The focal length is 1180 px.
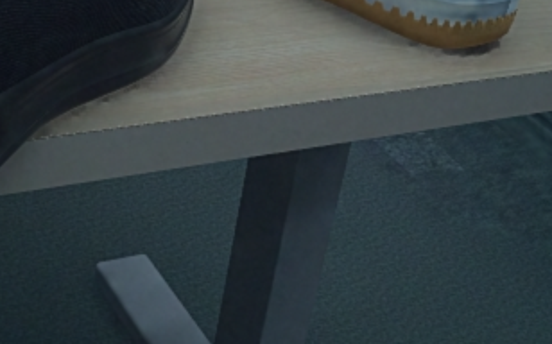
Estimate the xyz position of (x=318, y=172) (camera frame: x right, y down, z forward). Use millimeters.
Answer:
(34, 1, 944)

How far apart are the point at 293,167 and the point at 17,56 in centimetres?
52.5

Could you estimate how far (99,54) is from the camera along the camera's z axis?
47.8 centimetres

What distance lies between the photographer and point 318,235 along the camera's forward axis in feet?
3.230

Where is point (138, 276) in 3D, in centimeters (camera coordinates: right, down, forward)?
(-15.2, 11.6, 130.1)

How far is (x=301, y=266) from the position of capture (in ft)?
3.264

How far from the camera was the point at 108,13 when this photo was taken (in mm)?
472

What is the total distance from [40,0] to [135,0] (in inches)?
2.78

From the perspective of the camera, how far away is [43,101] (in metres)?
0.454

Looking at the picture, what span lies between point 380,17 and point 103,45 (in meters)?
0.180

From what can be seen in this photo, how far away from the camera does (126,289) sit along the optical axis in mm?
1279

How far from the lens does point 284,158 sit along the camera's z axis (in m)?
0.943

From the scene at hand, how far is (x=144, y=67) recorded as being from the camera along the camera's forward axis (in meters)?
0.506

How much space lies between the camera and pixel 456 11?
0.580m

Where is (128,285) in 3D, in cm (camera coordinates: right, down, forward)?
(-16.2, 12.4, 128.5)
